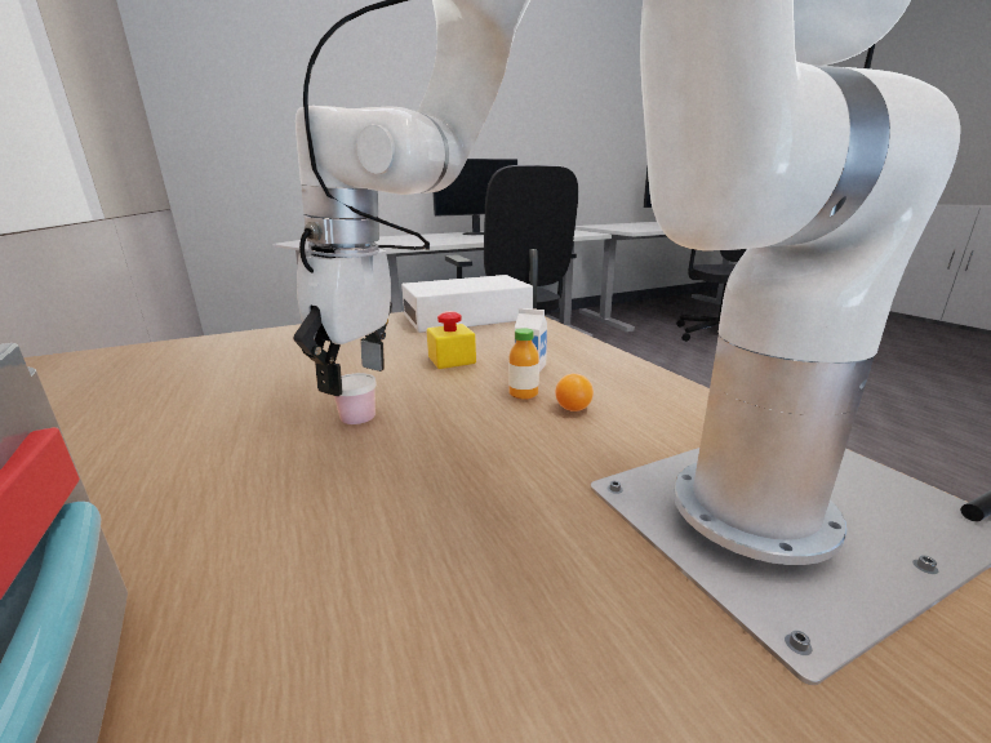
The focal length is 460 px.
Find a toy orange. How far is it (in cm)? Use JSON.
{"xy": [570, 387], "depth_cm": 58.4}
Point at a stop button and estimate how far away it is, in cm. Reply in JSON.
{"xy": [448, 339], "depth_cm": 74.2}
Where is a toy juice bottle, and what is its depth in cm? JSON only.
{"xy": [525, 370], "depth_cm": 62.4}
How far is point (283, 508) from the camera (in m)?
0.429
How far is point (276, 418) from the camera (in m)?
0.602
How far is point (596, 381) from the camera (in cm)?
70.0
